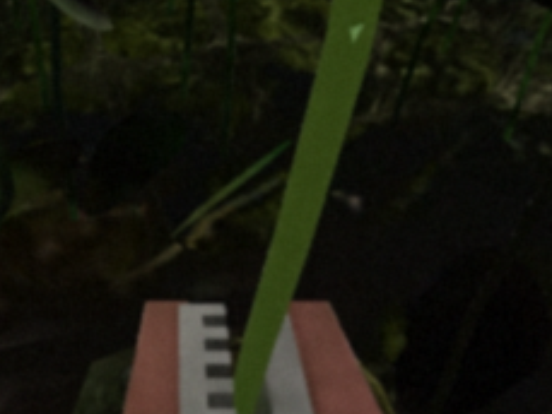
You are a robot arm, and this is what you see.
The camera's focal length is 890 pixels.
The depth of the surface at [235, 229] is 228 millimetres.
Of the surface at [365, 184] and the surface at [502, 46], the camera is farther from the surface at [502, 46].
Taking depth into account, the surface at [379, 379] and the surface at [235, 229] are 53 millimetres apart.
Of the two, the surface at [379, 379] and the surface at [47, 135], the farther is the surface at [47, 135].
